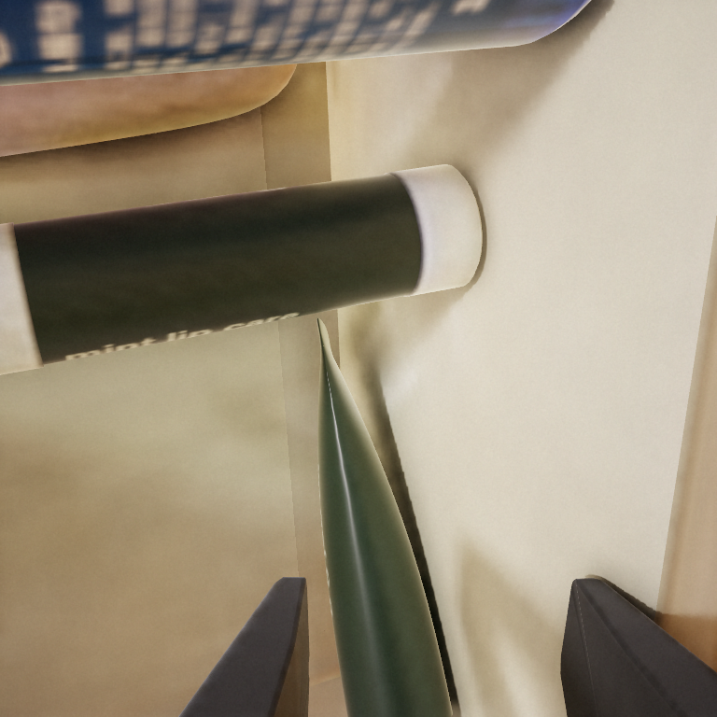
Q: What depth would a depth sensor at the camera report for the lip balm stick near column 230, row 263? I need it in centimetres. Digits only.
A: 9.2
Q: Say the depth of the small dark green tube near column 379, row 600. I need it in centimetres. Digits only.
A: 13.5
Q: Less than 7.7cm between the lens and the point at column 461, row 701? Write 1 for yes and 0 for no.
A: 0
Q: Estimate the distance that separates the lip balm stick near column 230, row 263 and the small dark green tube near column 379, row 600. I need it in centimetres. Digits only.
A: 6.7
Q: Guess how far the point at column 713, row 52 is from the lens. I need it in centimetres. Digits only.
A: 6.4
Q: Are the camera and the point at column 539, row 140 separated by more than 5cm? Write 1 for yes and 0 for no.
A: 1
Q: Order the point at column 170, row 492 and the point at column 623, row 667 by distance to the camera: which is closest?
A: point at column 623, row 667
Q: Report the depth value at the point at column 608, row 327. I need it in centimetres. Digits only.
A: 8.3
